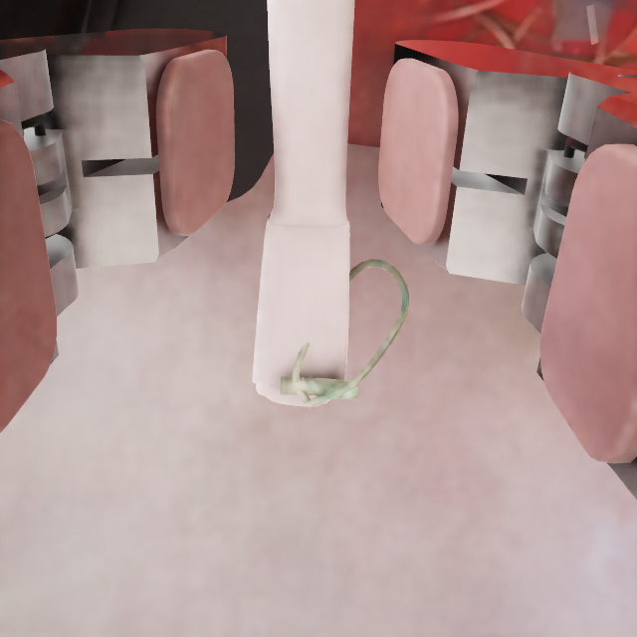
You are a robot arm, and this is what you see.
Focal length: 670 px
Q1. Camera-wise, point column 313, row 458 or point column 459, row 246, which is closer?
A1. point column 459, row 246

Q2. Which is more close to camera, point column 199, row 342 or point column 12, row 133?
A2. point column 12, row 133

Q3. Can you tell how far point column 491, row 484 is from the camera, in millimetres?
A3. 724 millimeters

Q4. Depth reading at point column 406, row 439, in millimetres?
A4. 735 millimeters

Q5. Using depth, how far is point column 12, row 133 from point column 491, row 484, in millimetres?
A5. 721 millimeters

